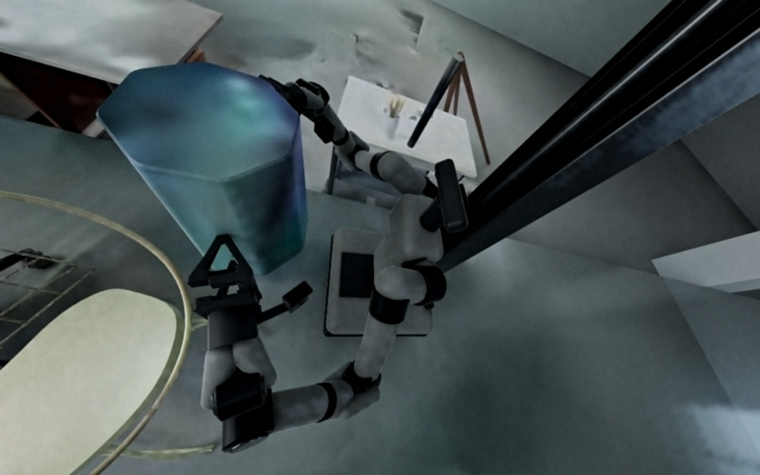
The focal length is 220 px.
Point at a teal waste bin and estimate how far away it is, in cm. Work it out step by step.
Location: (256, 194)
Endpoints: (162, 203), (290, 105)
Span in the image = √((290 - 162)² + (203 - 105)²) = 161 px
Real span ≈ 19.6 cm
Depth = focal length · real span / span in the image = 220 · 19.6 / 161 = 26.8 cm
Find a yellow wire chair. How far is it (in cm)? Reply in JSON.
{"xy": [79, 375], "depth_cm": 45.7}
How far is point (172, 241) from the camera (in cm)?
101.3
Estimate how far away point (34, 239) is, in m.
0.878
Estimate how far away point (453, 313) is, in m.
1.260
